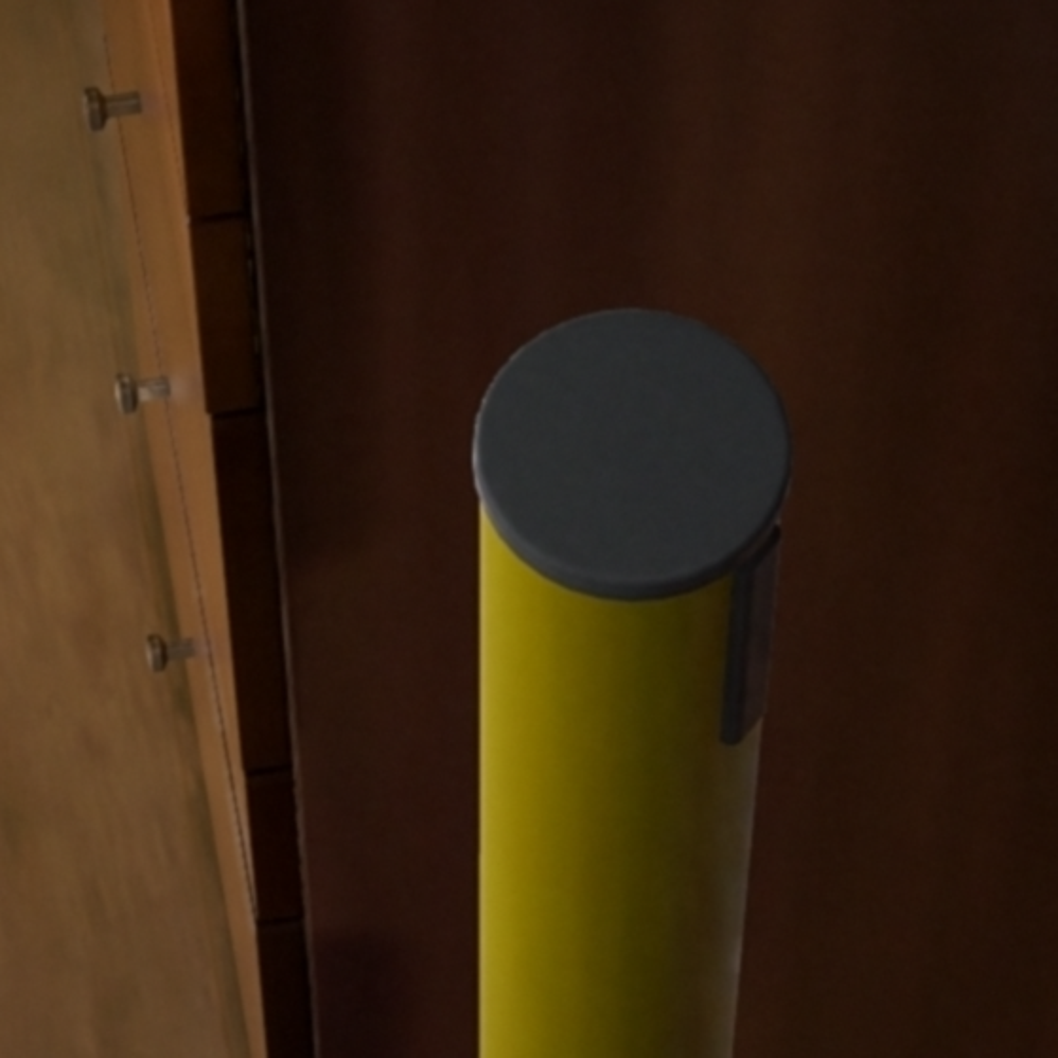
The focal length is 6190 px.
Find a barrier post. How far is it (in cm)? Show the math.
Location: (646, 750)
Opposite edges: (480, 683), (767, 683)
Span in pixels = 767 - 480 = 287 px
Physical span: about 6.6 cm
Depth = focal length * physical span / span in pixels = 6190 * 6.6 / 287 = 142.3 cm
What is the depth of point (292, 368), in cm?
168.8
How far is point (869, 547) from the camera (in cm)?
183.9
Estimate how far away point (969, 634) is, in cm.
190.1
